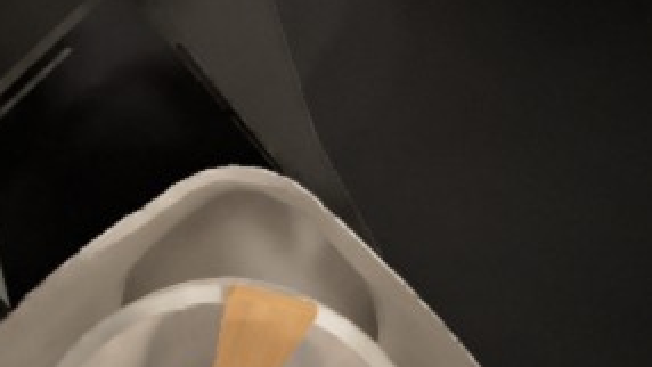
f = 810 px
Question: Which of the two, the surface at column 557, row 229 or the small wooden utensil at column 261, row 329, is further from the camera?
Answer: surface at column 557, row 229

Question: Estimate the camera's range to the surface at column 213, row 42. Report lengths in cm. No need to be exact. Digits only.
Answer: 13

Question: How far is the small wooden utensil at column 261, row 329 away from the surface at column 133, row 58 in cm? No need to be exact. Digits only.
Answer: 13

Question: Calculate the distance from the surface at column 632, row 199 to the surface at column 557, row 229. Report lengths in cm. No need to be exact. Digits only.
Answer: 2

Question: For this image, determine the depth of the surface at column 632, row 199. Report lengths in cm. No need to be exact. Digits only.
Answer: 22

Question: How far is it from the surface at column 495, row 162 over to the surface at column 318, row 64 in cm? No need to be exact. Digits only.
Answer: 5

